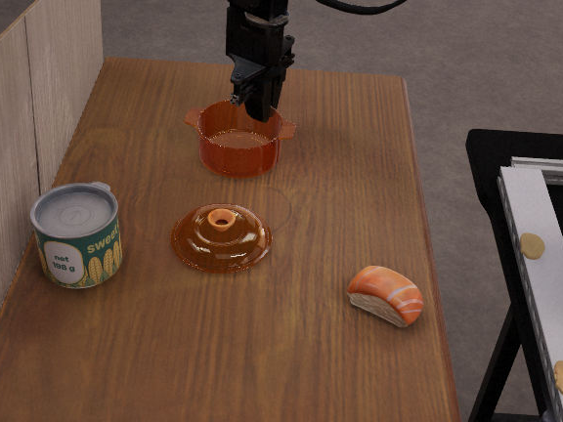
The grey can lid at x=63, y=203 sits 62.1 centimetres from the camera.
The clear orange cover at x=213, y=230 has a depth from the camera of 65.7 centimetres.
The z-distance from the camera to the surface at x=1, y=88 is 57.2 centimetres.
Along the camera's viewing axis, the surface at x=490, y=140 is 87.7 centimetres out.
